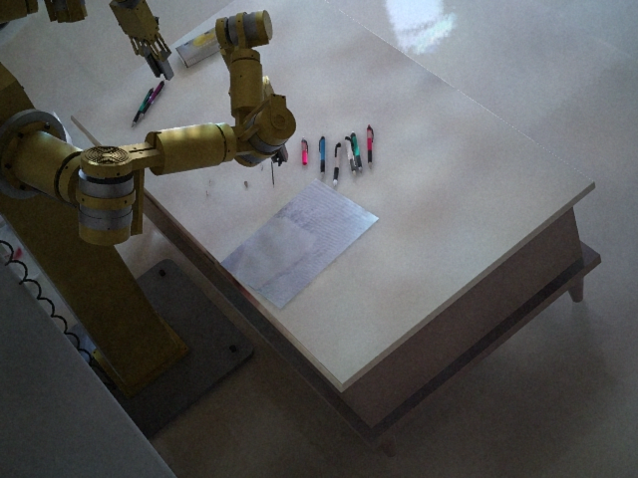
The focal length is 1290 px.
range to pixel (165, 59): 304 cm.
distance camera to pixel (352, 149): 294 cm.
pixel (235, 43) depth (from camera): 262 cm.
camera proximity pixel (101, 215) vs pixel (443, 369): Pixel (101, 215).
proximity winner pixel (266, 148) vs pixel (11, 269): Pixel (266, 148).
